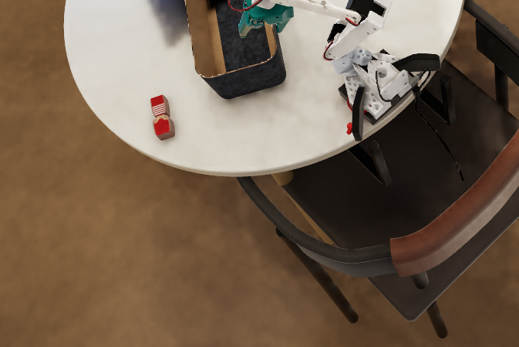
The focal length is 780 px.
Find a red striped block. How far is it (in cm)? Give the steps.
Location: (161, 106)
Edge pixels: (156, 96), (166, 138)
Span in pixels = sqrt((166 - 156)^2 + (138 - 96)^2) = 43 px
Physical span: about 7.5 cm
Depth = focal length * physical span / span in pixels = 780 * 7.5 / 43 = 136.0 cm
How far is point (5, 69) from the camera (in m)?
2.301
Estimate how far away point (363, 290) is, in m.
1.855
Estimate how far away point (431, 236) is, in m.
1.157
